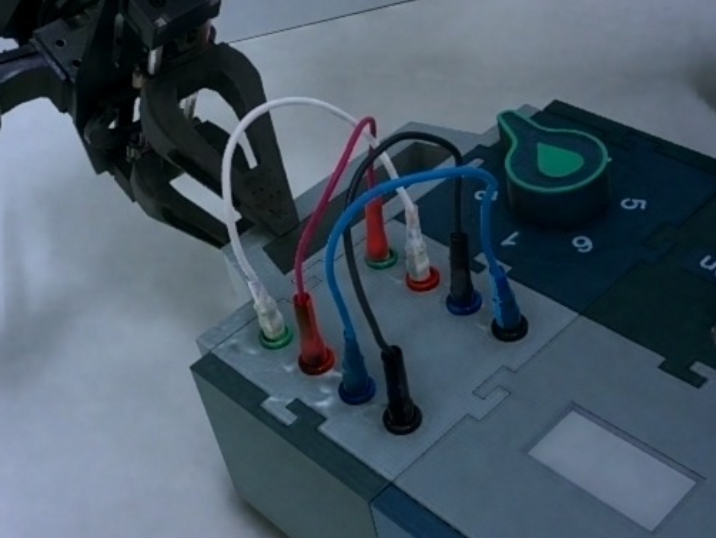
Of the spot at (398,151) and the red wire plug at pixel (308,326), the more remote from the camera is the spot at (398,151).
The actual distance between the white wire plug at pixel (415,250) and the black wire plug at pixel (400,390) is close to 74 mm.
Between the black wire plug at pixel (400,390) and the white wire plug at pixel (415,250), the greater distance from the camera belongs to the white wire plug.
